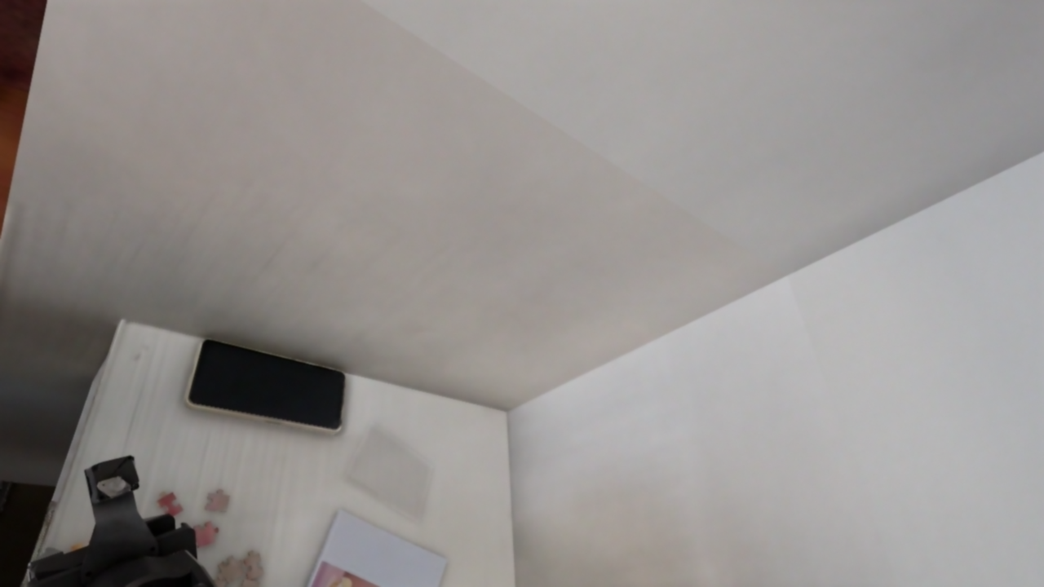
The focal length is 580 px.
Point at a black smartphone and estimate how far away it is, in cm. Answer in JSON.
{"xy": [243, 389], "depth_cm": 62.7}
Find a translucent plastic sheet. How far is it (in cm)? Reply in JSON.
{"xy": [392, 466], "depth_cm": 71.3}
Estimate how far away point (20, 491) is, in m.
1.005
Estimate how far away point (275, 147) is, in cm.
41.5
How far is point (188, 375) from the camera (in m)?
0.608
